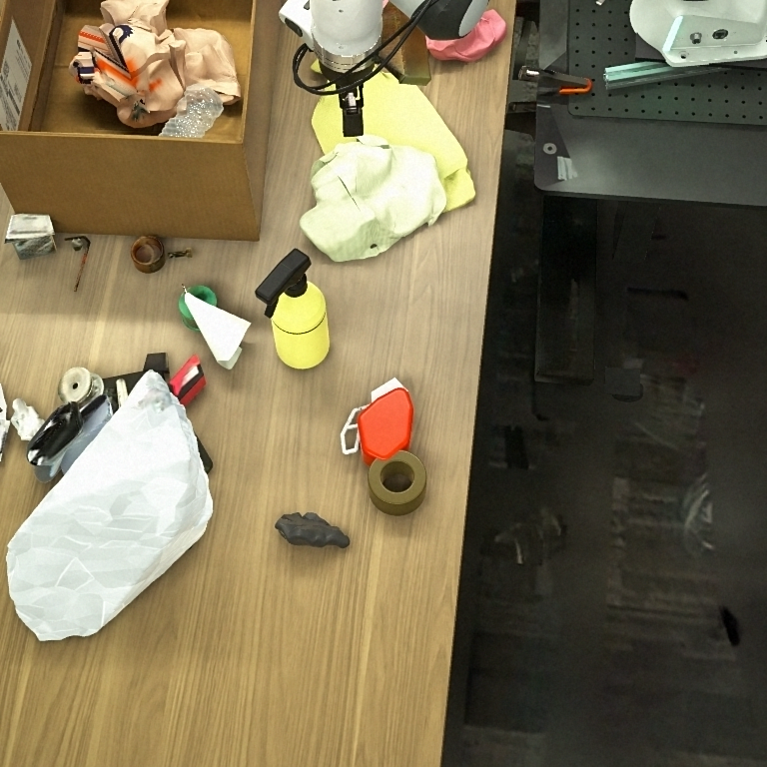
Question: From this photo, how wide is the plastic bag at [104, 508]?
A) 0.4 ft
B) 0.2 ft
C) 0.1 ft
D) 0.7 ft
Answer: D

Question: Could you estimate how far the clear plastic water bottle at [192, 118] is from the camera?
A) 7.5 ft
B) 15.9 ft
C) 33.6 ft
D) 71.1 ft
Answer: A

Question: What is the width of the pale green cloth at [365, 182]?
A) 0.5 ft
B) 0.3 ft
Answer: A

